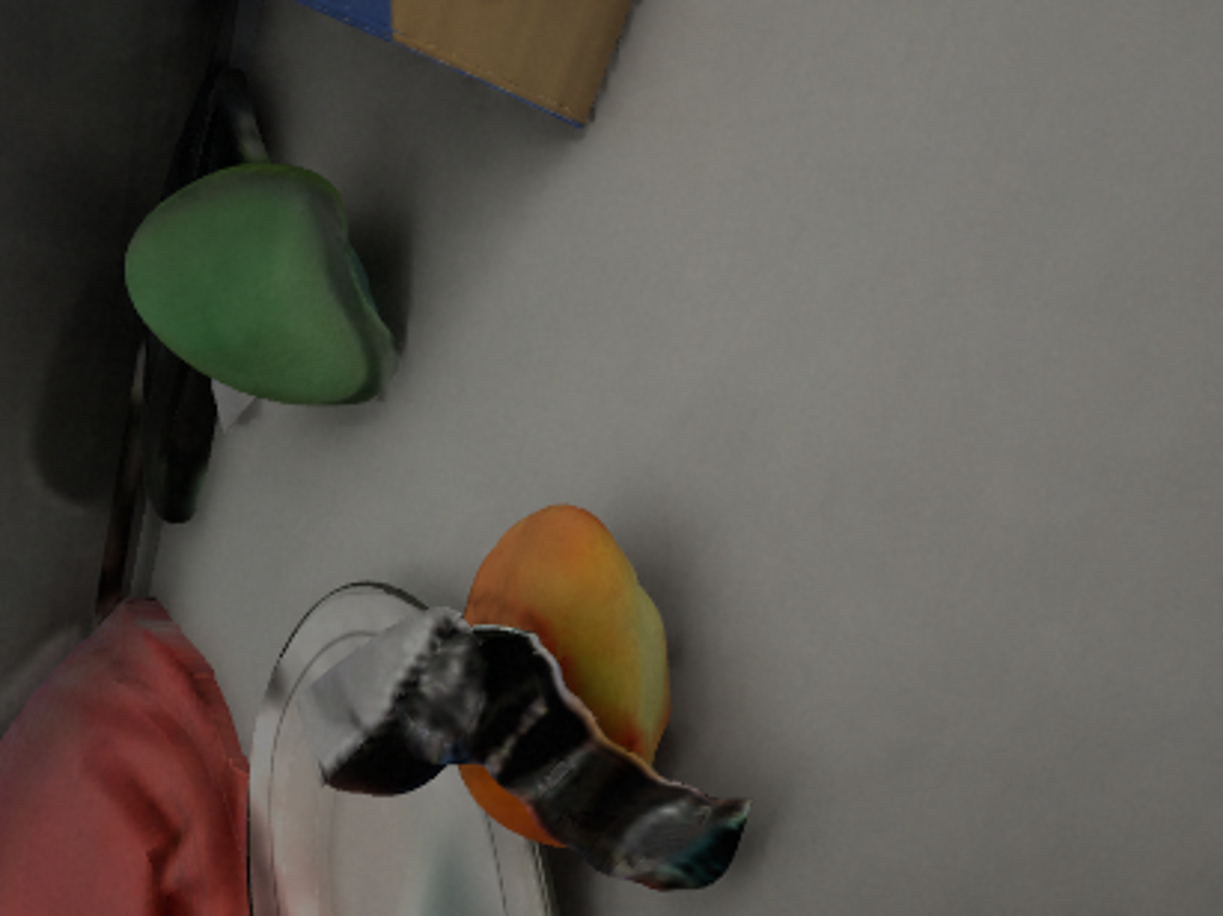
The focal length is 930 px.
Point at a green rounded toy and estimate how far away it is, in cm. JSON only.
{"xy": [284, 316], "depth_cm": 23.0}
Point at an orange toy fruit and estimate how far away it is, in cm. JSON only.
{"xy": [569, 617], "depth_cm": 14.0}
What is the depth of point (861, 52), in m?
0.145
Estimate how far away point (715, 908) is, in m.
0.162
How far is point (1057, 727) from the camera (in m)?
0.119
